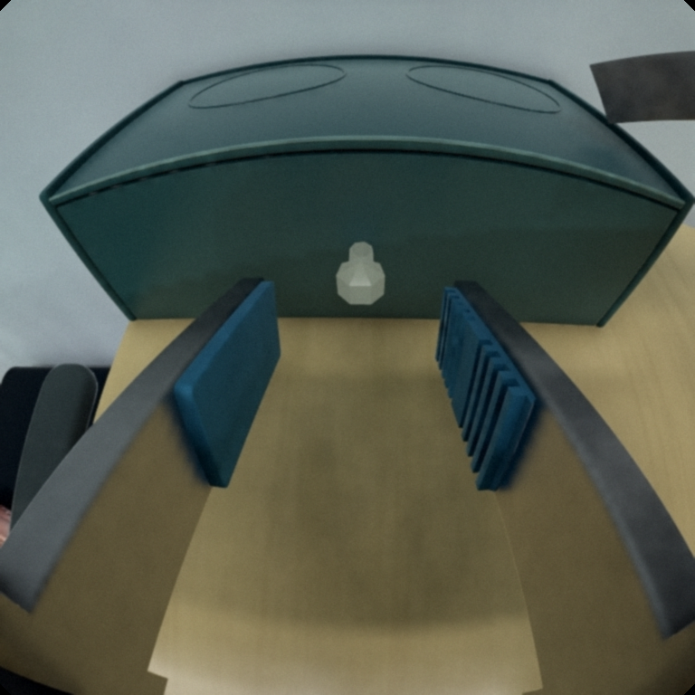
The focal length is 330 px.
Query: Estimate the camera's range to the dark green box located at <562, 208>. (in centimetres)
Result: 8.4 cm
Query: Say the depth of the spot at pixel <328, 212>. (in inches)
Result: 3.7 in
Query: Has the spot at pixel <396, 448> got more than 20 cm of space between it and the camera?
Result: no
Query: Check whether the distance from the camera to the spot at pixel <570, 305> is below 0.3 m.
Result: yes
